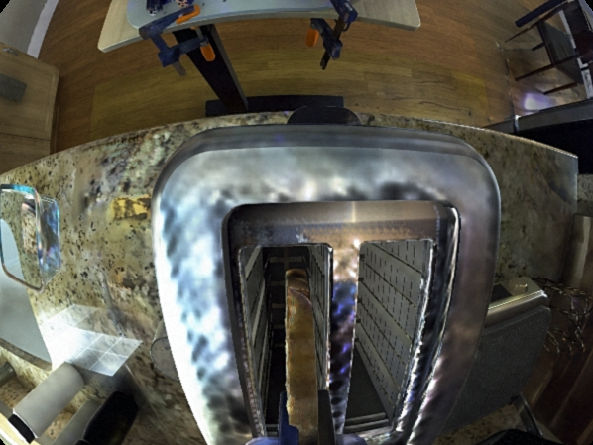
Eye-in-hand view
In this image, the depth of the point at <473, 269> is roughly 10.6 centimeters.
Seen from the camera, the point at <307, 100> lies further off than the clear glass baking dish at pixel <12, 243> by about 84.8 centimeters.
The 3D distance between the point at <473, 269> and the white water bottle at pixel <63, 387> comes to 63.6 centimeters.
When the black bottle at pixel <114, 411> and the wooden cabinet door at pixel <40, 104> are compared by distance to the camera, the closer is the black bottle.
